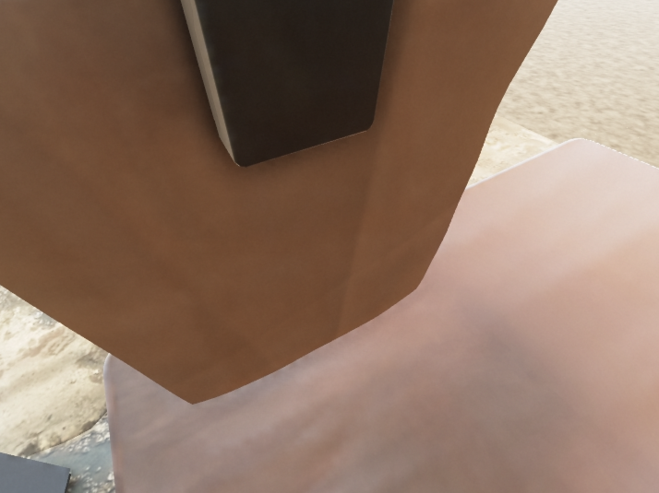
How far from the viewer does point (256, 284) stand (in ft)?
0.24

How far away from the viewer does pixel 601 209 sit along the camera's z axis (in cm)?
22.5

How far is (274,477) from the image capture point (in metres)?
0.12

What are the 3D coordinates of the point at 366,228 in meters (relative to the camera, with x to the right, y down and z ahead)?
(0.009, -0.004, 0.080)

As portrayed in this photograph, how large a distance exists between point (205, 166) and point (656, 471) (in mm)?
190

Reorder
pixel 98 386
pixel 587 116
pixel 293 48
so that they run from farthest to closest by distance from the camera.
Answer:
pixel 587 116 > pixel 98 386 > pixel 293 48

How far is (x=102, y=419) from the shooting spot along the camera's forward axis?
564mm

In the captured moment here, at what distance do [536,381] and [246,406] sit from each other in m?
0.13

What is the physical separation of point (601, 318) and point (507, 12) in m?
0.18

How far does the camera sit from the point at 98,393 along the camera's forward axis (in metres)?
0.59

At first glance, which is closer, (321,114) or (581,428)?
(321,114)

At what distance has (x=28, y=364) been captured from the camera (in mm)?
633

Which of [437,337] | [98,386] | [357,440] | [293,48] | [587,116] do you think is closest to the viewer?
[293,48]

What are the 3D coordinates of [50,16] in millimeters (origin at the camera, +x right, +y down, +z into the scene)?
(-26, -21, 29)

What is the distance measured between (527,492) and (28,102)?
0.572 ft

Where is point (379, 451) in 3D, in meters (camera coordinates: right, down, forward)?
(0.020, 0.085, 0.130)

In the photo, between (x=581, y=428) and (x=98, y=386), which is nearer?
(x=581, y=428)

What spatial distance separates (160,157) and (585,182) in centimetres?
29.7

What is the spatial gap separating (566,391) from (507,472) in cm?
4.8

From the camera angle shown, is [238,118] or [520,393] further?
[520,393]

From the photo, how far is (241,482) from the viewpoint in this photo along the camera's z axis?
124 mm

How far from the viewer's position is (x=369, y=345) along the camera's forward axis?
16.2 centimetres

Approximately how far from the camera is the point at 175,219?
51mm
